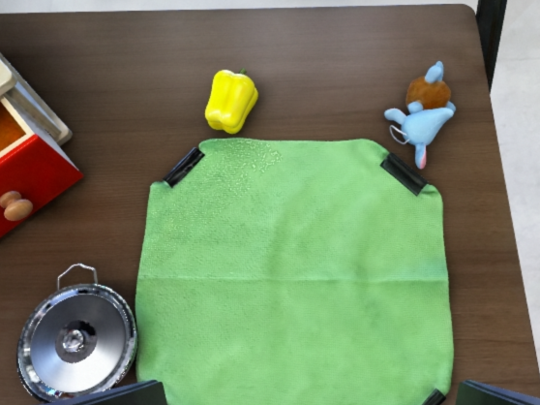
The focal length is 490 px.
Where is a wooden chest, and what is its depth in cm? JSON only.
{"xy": [45, 168], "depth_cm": 45.0}
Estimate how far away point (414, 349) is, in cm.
44.5
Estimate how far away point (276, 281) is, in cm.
46.6
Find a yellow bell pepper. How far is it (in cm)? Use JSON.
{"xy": [231, 98], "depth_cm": 49.8}
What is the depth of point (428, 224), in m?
0.49
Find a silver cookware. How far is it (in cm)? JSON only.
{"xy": [89, 347], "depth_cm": 41.4}
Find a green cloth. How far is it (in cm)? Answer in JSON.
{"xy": [273, 350], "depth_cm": 44.5}
